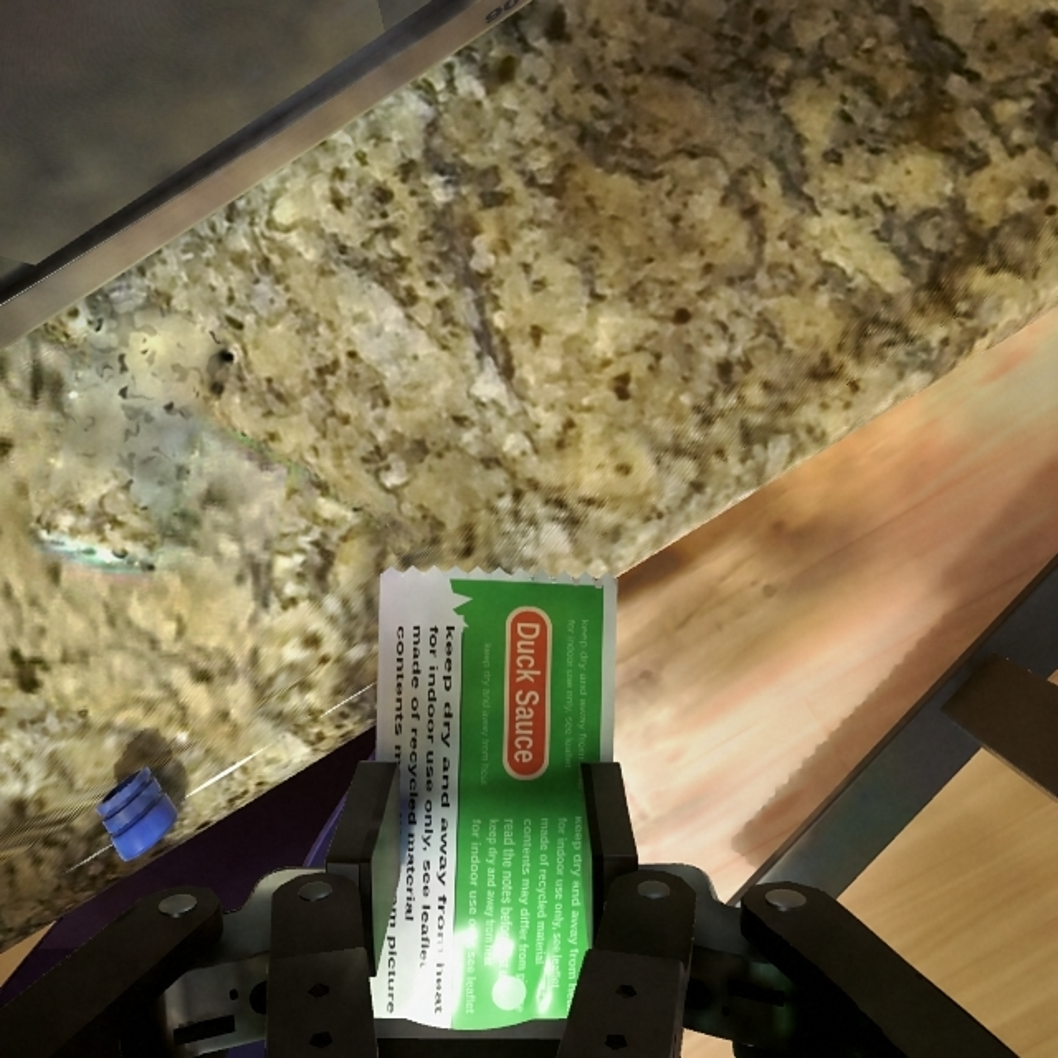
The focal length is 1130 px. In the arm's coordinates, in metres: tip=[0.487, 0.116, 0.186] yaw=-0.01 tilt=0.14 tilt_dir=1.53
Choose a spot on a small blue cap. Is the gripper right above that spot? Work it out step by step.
Small blue cap: pixel (141, 830)
Where the gripper would land: (508, 604)
Error right in the picture: about -0.127 m
Error up in the picture: about -0.075 m
Picture right, in the arm's axes = (cos(yaw), sin(yaw)) = (cos(-0.01), sin(-0.01)) = (1.000, -0.010)
Picture up, in the arm's axes = (-sin(yaw), cos(yaw)) = (0.010, 1.000)
Move = error right * picture right + error up * picture up = -0.127 * (1.000, -0.010) + (-0.075) * (0.010, 1.000) = (-0.128, -0.074) m
Goal = tip + move = (0.487, 0.116) + (-0.128, -0.074) = (0.359, 0.042) m
Distance to move = sqrt((-0.128)^2 + (-0.074)^2) = 0.148 m
Lined up (within 0.02 m)? 0.148 >= 0.02, so no
